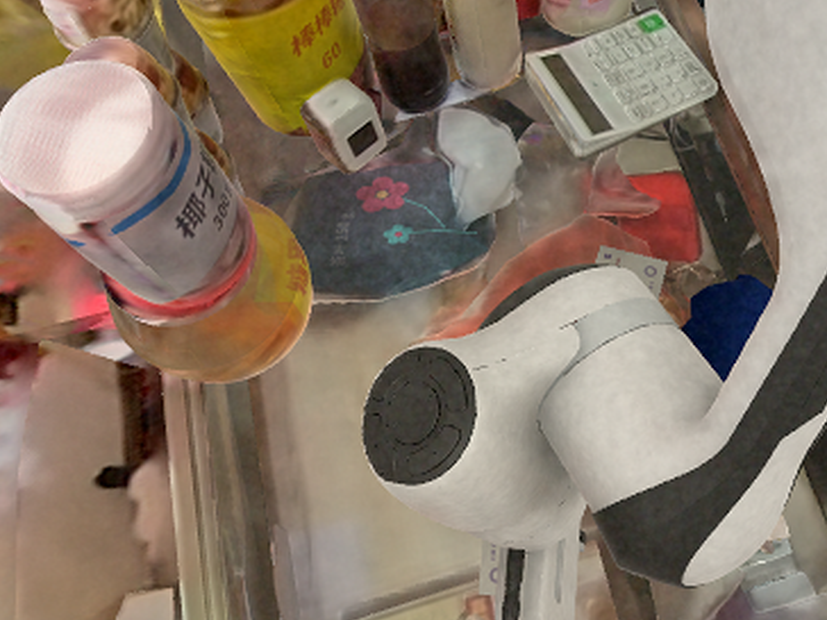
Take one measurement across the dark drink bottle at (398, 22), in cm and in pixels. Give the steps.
True size: about 6.3 cm
Edge pixels: (363, 31), (433, 15)
Apparent size = sqrt((433 - 363)^2 + (31 - 15)^2) = 72 px
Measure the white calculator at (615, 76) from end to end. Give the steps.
True size: about 16.1 cm
Edge pixels: (547, 112), (683, 42)
Apparent size = sqrt((683 - 547)^2 + (112 - 42)^2) = 153 px
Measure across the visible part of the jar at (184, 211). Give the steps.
True size: about 9.7 cm
Edge pixels: (106, 272), (227, 178)
Apparent size = sqrt((227 - 106)^2 + (272 - 178)^2) = 153 px
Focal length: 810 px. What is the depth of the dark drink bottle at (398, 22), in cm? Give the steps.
Depth = focal length * true size / apparent size = 810 * 6.3 / 72 = 70.9 cm
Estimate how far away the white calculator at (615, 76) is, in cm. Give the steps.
Depth = focal length * true size / apparent size = 810 * 16.1 / 153 = 85.2 cm
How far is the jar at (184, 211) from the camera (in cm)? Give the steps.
Depth = focal length * true size / apparent size = 810 * 9.7 / 153 = 51.4 cm
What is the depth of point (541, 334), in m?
0.417
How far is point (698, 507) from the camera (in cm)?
36.1
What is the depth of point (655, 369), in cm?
40.3
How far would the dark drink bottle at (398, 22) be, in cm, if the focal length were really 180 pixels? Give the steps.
Depth = focal length * true size / apparent size = 180 * 6.3 / 72 = 15.8 cm
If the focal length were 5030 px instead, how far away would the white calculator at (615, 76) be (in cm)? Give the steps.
Depth = focal length * true size / apparent size = 5030 * 16.1 / 153 = 529.3 cm
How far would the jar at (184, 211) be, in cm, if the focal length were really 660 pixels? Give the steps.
Depth = focal length * true size / apparent size = 660 * 9.7 / 153 = 41.8 cm
